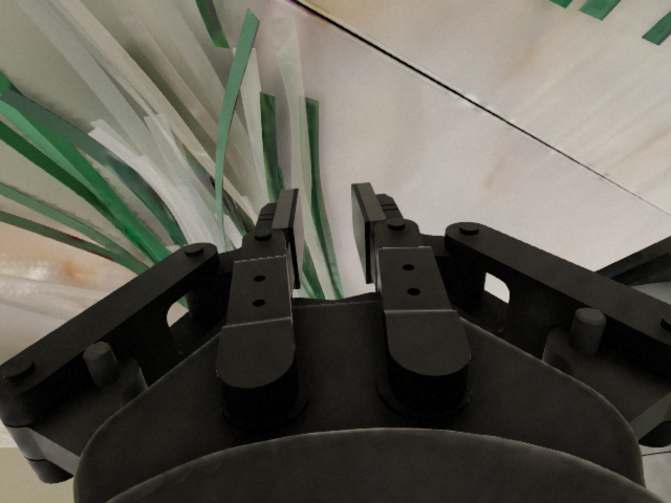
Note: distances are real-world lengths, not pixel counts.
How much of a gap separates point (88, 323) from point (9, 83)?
0.523ft

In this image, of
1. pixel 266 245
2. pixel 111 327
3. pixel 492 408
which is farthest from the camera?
pixel 266 245

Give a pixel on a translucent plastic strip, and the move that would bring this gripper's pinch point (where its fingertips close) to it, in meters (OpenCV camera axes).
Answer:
(300, 137), offset (-0.014, -0.042, 0.045)

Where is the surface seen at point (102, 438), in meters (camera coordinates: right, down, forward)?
(-0.036, 0.029, 0.062)

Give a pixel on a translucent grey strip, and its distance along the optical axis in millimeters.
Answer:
[215, 95], 191 millimeters

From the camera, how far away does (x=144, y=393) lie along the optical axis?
0.07 meters

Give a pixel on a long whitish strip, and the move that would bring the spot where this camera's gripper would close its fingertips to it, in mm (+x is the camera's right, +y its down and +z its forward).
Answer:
[71, 56], offset (-107, -69, 14)

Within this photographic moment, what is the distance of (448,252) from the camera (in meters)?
0.11

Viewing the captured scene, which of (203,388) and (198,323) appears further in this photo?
(198,323)

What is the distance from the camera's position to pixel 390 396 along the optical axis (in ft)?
0.21

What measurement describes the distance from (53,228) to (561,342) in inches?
11.51

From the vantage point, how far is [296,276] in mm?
132

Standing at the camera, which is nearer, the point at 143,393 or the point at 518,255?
the point at 143,393

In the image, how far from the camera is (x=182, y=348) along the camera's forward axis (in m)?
0.11

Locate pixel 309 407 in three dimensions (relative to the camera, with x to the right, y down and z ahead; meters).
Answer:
(-0.004, 0.024, 0.066)

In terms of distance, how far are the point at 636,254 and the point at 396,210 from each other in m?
0.35

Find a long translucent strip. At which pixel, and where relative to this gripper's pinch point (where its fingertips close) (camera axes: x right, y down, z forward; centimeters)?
[49,314], offset (-25.5, 7.0, 20.9)

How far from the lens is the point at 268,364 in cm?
6.2

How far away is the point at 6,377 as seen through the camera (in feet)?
0.23

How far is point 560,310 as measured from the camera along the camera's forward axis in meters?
0.09
